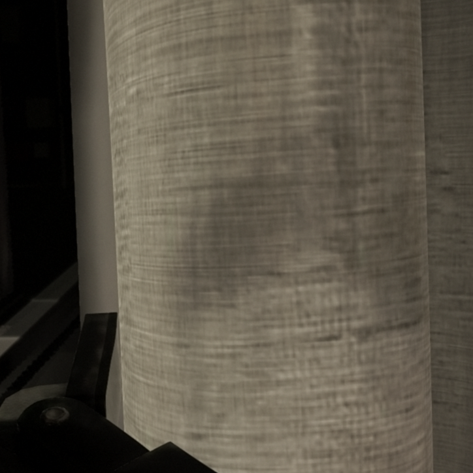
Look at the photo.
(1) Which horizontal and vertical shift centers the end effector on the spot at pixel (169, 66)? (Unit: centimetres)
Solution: left by 3.1 cm, then up by 5.9 cm
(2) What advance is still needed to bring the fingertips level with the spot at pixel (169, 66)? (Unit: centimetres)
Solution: 1.9 cm
